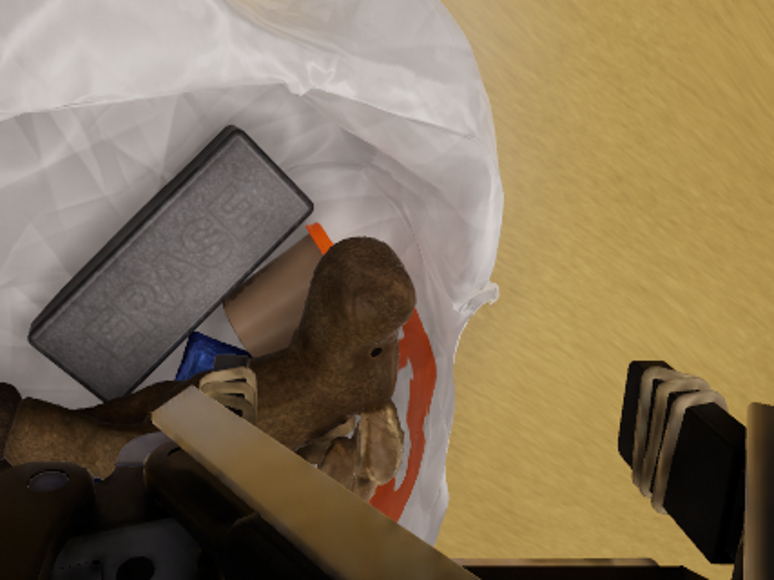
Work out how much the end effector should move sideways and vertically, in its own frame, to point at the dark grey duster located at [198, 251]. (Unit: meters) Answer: 0.067 meters left and 0.013 meters down.
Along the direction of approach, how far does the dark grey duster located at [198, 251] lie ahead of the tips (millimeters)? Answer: 159 millimeters.
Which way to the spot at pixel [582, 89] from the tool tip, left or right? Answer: Right.
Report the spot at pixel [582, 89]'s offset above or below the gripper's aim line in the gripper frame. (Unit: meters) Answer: 0.048 meters up.
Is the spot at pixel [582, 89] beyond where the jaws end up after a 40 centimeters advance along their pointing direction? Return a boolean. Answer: False
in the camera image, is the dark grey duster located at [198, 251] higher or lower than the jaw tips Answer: Higher.
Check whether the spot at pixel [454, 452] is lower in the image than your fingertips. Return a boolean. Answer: True.
